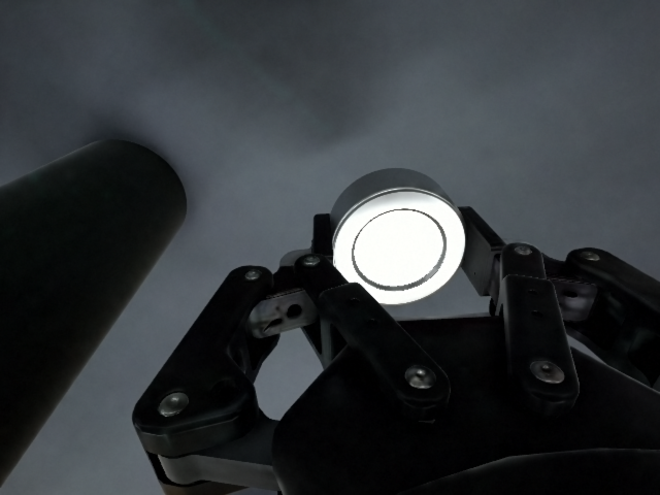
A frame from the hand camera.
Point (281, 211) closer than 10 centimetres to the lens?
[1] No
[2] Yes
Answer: 1
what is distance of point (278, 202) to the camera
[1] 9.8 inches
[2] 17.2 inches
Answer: 1
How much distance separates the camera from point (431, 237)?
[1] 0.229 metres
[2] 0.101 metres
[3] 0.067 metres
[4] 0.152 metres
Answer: 4
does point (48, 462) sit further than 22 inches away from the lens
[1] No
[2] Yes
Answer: 1
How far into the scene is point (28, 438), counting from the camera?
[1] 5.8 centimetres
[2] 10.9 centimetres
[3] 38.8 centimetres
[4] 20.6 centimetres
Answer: 2
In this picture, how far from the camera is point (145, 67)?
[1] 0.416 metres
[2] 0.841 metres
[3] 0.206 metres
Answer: 3
